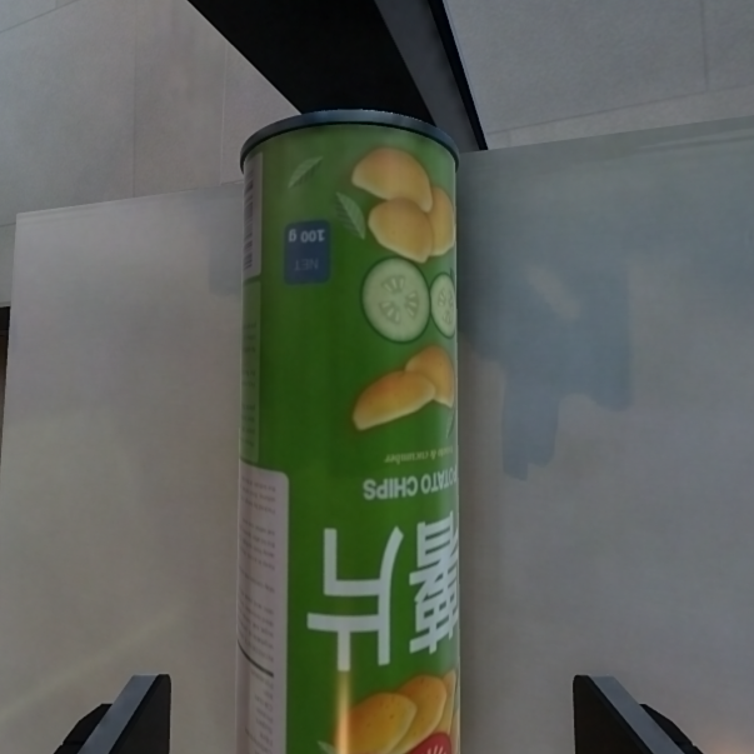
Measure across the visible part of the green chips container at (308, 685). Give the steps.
Physical size ≈ 6.1 cm
Edge pixels: (239, 464), (457, 464)
Size in pixels = 457 - 239 = 218 px
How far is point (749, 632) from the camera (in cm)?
14.2
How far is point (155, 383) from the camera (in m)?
0.233
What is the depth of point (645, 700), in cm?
15.1
